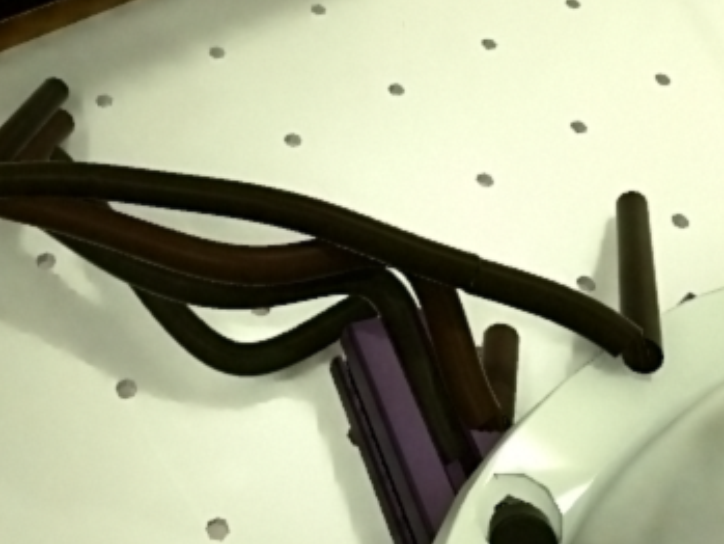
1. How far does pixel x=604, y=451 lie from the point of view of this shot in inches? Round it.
8
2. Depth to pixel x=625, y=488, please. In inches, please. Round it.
7
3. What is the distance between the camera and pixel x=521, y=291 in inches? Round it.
8
